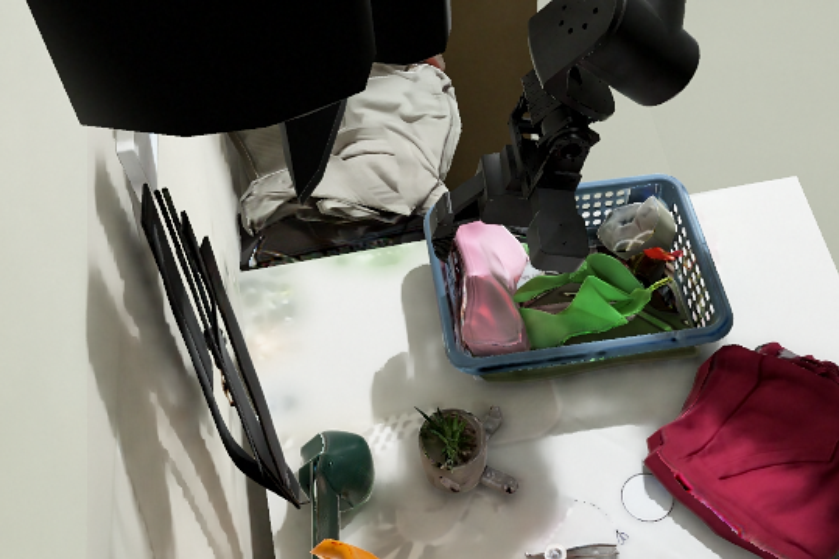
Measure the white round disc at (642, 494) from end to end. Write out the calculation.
Physical span ≈ 5.1 cm
Opposite edges: (627, 479), (664, 516)
Span in the image = √((664 − 627)² + (516 − 479)²) = 52 px
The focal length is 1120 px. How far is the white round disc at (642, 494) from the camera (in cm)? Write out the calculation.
Depth = focal length × physical span / span in the image = 1120 × 5.1 / 52 = 109.8 cm
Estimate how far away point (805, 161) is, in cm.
222.9
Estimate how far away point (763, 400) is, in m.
1.14
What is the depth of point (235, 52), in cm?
52.7
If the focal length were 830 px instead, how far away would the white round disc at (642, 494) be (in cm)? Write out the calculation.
Depth = focal length × physical span / span in the image = 830 × 5.1 / 52 = 81.4 cm
